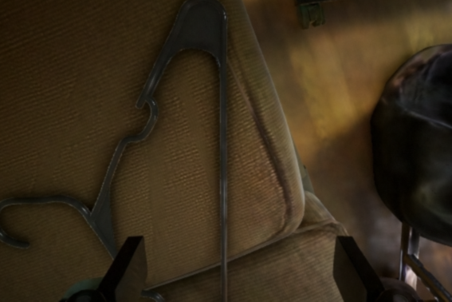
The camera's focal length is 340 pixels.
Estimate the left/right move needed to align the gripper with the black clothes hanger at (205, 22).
left by 28 mm
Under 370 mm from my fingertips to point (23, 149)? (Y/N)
Y
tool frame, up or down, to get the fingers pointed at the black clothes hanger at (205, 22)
up
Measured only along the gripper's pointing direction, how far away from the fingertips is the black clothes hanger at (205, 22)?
157 mm
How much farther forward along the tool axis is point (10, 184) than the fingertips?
165 mm
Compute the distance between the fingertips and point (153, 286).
260 mm
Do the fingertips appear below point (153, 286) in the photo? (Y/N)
N
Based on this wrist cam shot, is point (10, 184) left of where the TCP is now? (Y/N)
Y
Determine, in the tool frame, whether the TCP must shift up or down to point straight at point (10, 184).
down
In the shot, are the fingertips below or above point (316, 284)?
above
